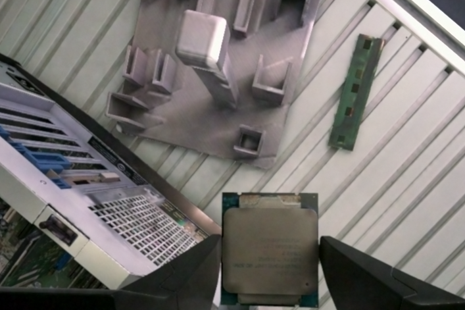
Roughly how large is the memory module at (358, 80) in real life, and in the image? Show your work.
Actual size ≈ 13.5 cm
Edge pixels: (339, 148), (372, 36)
Size in pixels = √((372 − 339)² + (148 − 36)²) = 117 px
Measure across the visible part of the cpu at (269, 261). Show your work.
Actual size ≈ 5.2 cm
Edge pixels: (269, 306), (270, 192)
Size in pixels = √((270 − 269)² + (306 − 192)²) = 114 px
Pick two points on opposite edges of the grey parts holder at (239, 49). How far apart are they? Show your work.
Actual size ≈ 20.9 cm
Edge pixels: (135, 28), (299, 73)
Size in pixels = √((299 − 135)² + (73 − 28)²) = 170 px
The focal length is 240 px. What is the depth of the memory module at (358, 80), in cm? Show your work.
Distance from the camera = focal length × actual size / size in pixels = 240 × 13.5 / 117 = 27.7 cm
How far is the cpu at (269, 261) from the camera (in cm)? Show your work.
Distance from the camera = focal length × actual size / size in pixels = 240 × 5.2 / 114 = 10.9 cm
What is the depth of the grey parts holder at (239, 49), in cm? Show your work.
Distance from the camera = focal length × actual size / size in pixels = 240 × 20.9 / 170 = 29.5 cm
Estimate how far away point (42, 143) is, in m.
0.224
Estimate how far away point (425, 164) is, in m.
0.291
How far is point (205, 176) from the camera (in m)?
0.311
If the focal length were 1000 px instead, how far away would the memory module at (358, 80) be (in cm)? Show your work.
Distance from the camera = focal length × actual size / size in pixels = 1000 × 13.5 / 117 = 115.4 cm
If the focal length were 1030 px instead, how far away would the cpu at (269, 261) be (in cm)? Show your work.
Distance from the camera = focal length × actual size / size in pixels = 1030 × 5.2 / 114 = 47.0 cm
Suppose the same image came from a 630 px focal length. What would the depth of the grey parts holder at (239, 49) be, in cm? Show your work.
Distance from the camera = focal length × actual size / size in pixels = 630 × 20.9 / 170 = 77.5 cm
